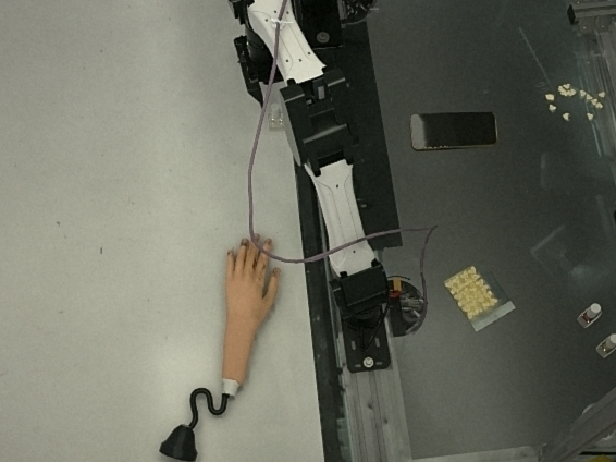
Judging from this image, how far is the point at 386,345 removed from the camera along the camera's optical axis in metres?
1.651

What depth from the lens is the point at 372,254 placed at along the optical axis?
1537 millimetres

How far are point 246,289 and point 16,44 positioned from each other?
2.193 ft

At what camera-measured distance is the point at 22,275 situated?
171.3 cm

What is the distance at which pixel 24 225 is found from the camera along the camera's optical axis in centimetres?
174.6

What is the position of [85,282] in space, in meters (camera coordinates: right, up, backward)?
(-0.377, -0.088, -1.706)

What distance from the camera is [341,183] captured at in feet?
4.787

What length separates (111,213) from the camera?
1753 millimetres

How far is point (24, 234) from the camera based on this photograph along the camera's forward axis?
1740mm

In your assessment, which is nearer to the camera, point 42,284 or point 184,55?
point 42,284

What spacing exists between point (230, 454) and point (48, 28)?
87.3 cm

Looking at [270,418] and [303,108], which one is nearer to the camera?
[303,108]

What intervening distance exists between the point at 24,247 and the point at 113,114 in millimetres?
290

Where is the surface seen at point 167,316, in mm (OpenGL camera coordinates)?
(-236, -143, -1683)

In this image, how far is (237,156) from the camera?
1790 millimetres

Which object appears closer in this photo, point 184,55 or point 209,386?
point 209,386

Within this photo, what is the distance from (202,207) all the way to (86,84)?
13.13 inches
